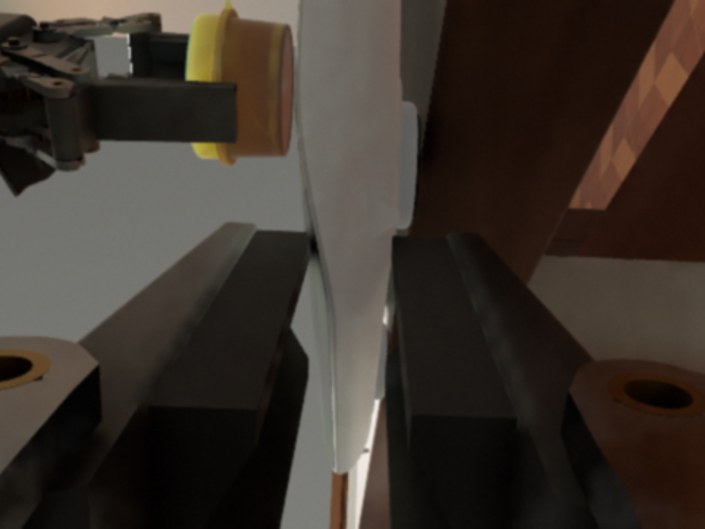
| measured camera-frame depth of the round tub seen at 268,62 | 13.0 inches. |
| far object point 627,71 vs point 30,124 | Point 30,124. |
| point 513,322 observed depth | 2.8 inches. |
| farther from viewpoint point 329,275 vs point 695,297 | Point 695,297. |
